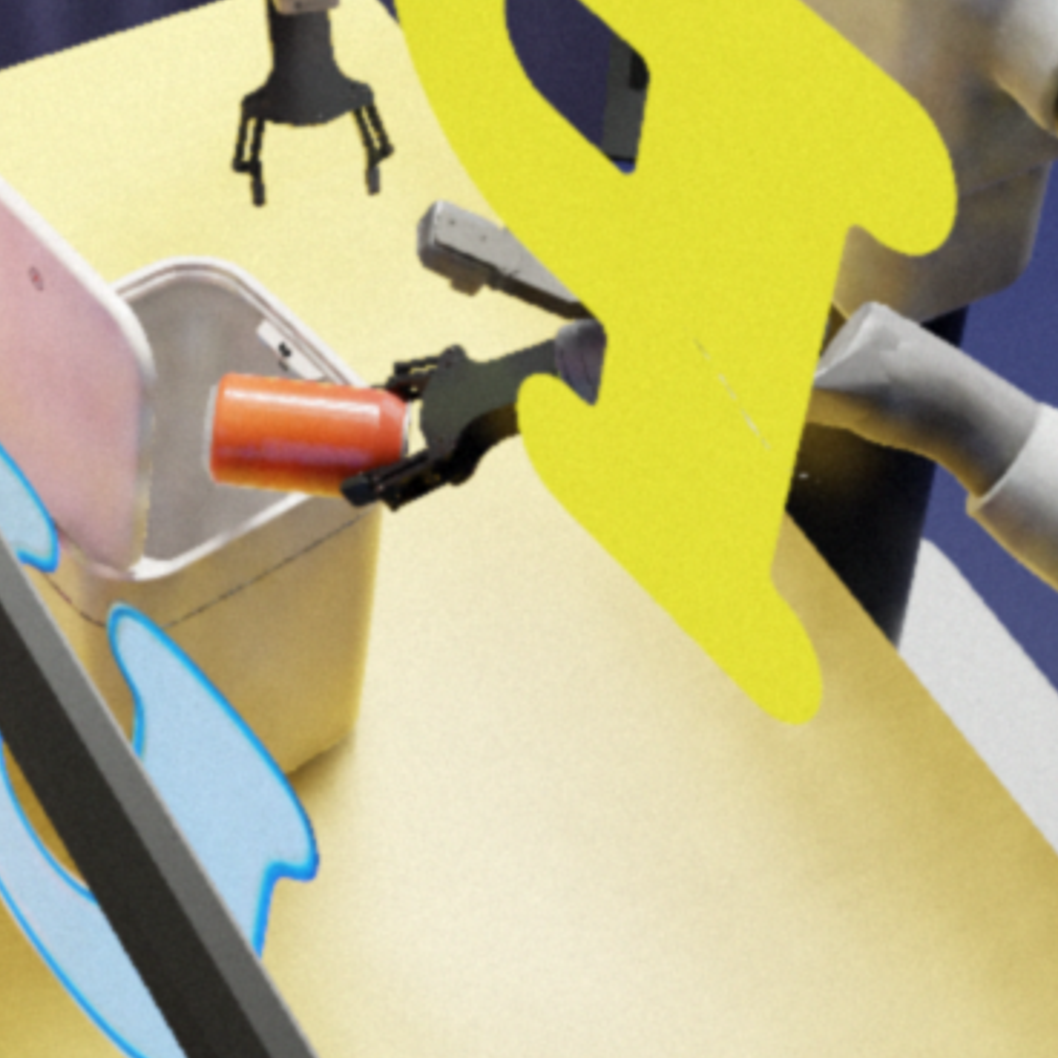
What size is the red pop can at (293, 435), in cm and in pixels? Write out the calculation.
True size ≈ 11.6 cm
Opposite edges: (204, 426), (407, 448)
Size in the image = √((407 - 204)² + (448 - 426)²) = 204 px
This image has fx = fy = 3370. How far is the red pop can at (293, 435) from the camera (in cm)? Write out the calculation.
Depth = focal length × true size / size in the image = 3370 × 11.6 / 204 = 191.6 cm
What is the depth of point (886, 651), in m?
2.366
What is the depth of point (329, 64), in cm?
231.6
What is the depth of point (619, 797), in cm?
225.9
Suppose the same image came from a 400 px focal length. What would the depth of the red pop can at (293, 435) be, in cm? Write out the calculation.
Depth = focal length × true size / size in the image = 400 × 11.6 / 204 = 22.7 cm
